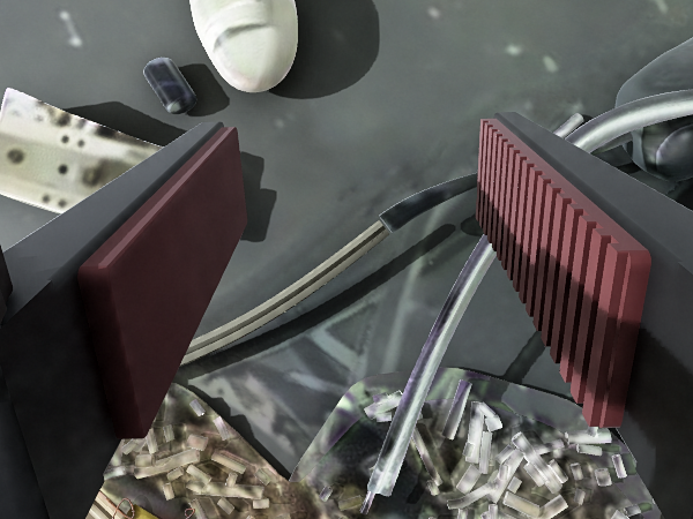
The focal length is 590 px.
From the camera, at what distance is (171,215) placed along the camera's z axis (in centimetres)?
7.7

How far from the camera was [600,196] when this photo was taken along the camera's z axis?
0.228 feet

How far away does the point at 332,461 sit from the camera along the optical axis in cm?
20.1

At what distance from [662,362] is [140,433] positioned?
54mm

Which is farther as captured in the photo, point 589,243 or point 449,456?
point 449,456

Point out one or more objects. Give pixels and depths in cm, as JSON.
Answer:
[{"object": "cream inline switch", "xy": [241, 25], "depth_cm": 19.9}]

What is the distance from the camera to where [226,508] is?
19.8 centimetres

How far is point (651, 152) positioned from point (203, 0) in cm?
15.6

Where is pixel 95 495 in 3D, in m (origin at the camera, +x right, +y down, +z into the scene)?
(-0.025, 0.024, 0.060)

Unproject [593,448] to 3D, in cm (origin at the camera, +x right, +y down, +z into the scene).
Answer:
(7.9, 6.0, 18.9)

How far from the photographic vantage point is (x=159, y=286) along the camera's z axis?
0.237 ft

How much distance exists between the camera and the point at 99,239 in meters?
0.06

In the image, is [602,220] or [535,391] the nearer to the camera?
[602,220]

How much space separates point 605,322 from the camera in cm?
6.0

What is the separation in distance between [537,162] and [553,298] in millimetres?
22

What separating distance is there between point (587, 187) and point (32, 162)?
19.4 cm

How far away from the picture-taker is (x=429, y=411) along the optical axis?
0.20m

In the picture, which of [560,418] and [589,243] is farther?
[560,418]
